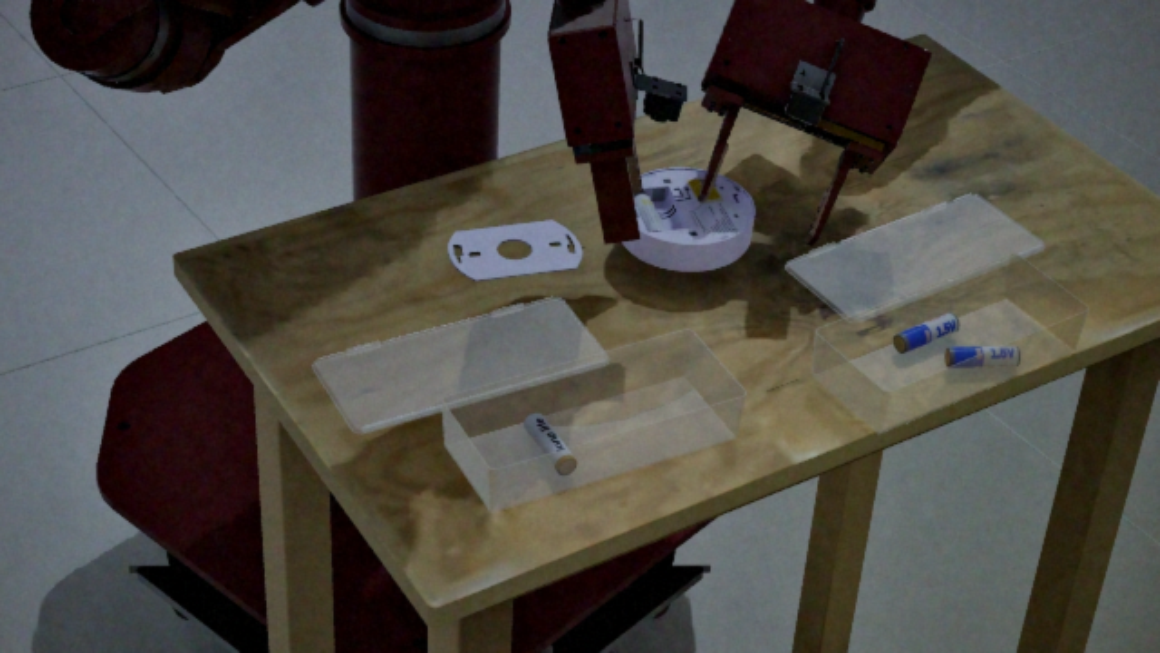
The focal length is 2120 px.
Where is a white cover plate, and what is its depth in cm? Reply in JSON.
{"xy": [486, 267], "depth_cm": 149.4}
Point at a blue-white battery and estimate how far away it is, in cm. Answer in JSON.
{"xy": [905, 343], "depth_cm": 142.8}
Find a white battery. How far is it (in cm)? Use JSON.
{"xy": [541, 434], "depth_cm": 133.3}
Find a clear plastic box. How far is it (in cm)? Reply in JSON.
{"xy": [995, 294], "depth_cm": 148.6}
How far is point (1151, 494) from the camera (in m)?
2.40
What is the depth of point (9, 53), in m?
3.05
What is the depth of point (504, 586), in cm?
125.4
